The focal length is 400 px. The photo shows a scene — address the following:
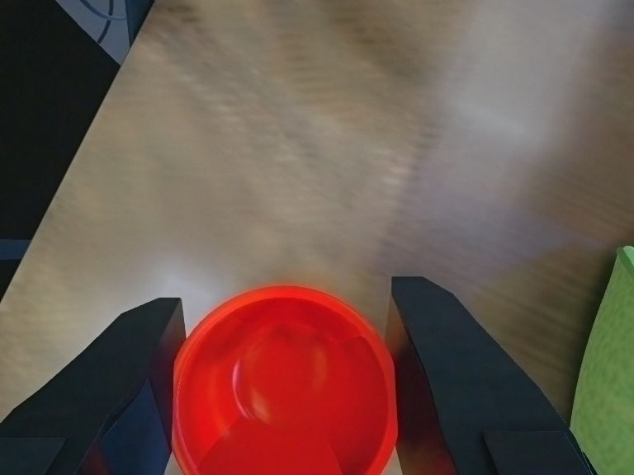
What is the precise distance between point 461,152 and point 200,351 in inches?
4.25

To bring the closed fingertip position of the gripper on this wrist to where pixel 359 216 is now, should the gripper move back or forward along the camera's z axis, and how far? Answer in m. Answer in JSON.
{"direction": "forward", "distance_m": 0.048}

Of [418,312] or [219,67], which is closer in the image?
[418,312]

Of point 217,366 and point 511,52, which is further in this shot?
point 511,52

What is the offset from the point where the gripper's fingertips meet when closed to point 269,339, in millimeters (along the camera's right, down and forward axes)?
(-6, 6, 12)

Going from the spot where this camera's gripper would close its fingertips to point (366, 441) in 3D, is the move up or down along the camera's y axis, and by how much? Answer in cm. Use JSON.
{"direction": "down", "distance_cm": 2.4}

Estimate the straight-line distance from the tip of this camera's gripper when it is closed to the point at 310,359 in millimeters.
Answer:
17

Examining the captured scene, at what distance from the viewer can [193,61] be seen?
14.1cm

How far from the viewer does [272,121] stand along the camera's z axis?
0.140m

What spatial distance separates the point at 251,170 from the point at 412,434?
99 millimetres

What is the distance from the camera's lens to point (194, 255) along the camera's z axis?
13.8cm

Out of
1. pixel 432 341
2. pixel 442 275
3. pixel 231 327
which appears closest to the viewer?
pixel 432 341

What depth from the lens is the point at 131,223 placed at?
13.8 cm

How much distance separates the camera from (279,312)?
0.317ft

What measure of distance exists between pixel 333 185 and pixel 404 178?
0.99 inches

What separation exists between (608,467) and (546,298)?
2.07 inches

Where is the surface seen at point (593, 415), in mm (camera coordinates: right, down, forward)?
(77, 49, 111)

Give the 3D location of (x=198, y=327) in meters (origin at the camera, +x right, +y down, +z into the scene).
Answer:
(-0.024, 0.018, 0.081)

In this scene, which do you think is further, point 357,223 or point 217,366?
point 357,223

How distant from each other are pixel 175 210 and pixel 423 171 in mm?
87

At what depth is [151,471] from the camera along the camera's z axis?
0.226 ft

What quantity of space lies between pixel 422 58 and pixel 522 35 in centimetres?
3.7

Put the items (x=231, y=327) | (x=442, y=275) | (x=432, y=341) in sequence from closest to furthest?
(x=432, y=341) < (x=231, y=327) < (x=442, y=275)

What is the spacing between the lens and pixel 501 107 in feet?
0.463

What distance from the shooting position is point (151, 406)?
6.9cm

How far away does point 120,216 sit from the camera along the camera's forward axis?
13.8 centimetres

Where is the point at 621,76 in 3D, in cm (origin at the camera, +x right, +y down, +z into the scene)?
(10.8, -5.7, 14.2)
